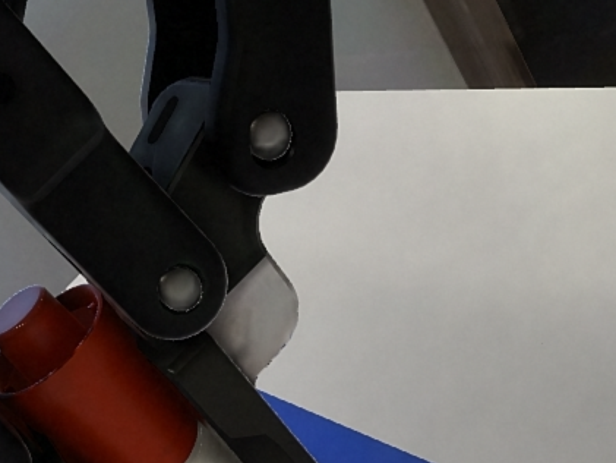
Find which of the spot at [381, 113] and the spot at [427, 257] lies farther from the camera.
the spot at [381, 113]
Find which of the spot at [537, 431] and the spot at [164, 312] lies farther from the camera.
the spot at [537, 431]
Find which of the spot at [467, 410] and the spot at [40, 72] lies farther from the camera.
the spot at [467, 410]
